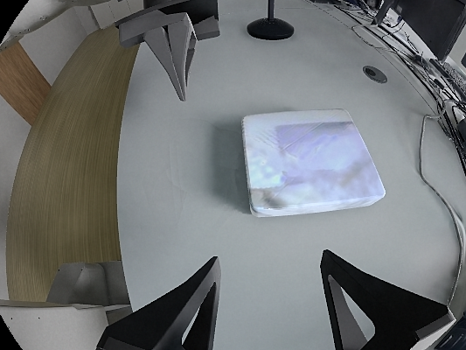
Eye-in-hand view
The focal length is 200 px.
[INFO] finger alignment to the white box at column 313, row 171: Right by 4.7 centimeters, up by 2.1 centimeters.
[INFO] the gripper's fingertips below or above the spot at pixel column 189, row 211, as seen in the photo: Below.
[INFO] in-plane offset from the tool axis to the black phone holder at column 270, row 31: Right by 2.1 centimeters, up by 25.7 centimeters.
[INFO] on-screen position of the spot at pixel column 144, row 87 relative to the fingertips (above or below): Above.
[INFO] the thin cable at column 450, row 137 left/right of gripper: Right.
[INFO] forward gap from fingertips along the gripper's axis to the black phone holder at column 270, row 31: 36.1 centimeters.
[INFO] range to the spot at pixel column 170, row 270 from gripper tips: 13.9 centimeters.
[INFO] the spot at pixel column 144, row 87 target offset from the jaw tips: Left by 22.3 centimeters, up by 13.4 centimeters, forward by 26.9 centimeters.
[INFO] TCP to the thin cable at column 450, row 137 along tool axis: 18.2 centimeters.
